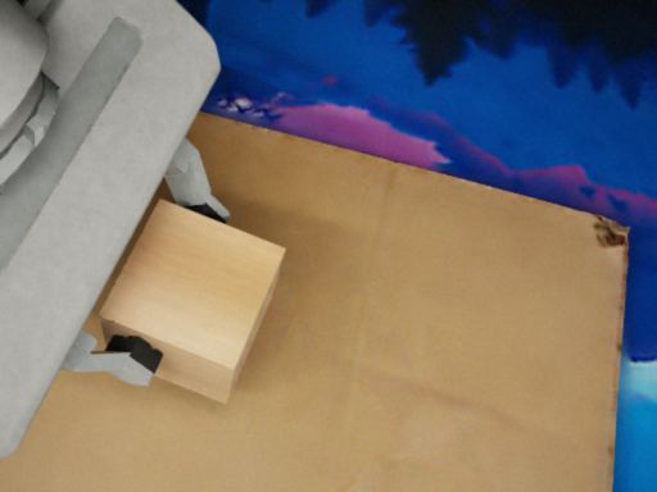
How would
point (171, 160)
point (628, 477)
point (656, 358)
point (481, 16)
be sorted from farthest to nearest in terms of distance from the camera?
point (481, 16), point (656, 358), point (628, 477), point (171, 160)

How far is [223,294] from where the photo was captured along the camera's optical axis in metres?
0.338

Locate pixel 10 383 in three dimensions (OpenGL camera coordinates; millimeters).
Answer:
(-109, -47, -276)

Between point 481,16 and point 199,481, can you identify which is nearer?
point 199,481

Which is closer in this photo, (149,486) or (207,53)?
(207,53)

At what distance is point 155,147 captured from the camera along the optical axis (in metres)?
0.329

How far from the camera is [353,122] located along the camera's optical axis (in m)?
0.494

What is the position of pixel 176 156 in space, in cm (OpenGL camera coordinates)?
(-6.6, 3.8, -34.7)

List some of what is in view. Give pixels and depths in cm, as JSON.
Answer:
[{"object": "wooden block", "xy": [194, 319], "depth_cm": 33.1}]

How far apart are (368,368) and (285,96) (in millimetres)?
182

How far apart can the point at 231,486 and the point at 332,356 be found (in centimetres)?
8.2

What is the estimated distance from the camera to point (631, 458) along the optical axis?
0.421 meters

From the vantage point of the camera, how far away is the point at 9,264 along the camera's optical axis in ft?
0.911

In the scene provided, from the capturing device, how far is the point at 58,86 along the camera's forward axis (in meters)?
0.298

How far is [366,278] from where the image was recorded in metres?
0.439

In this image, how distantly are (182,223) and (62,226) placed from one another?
0.064 m

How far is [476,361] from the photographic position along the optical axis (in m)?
0.425

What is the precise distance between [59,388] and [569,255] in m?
0.284
